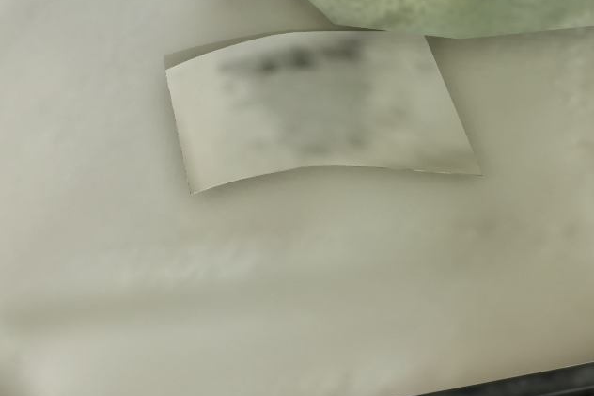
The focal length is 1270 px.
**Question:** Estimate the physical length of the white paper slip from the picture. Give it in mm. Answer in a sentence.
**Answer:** The physical length of the white paper slip comes to roughly 56 mm.

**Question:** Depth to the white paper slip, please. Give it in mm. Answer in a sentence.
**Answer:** The white paper slip sits 257 mm from the camera.

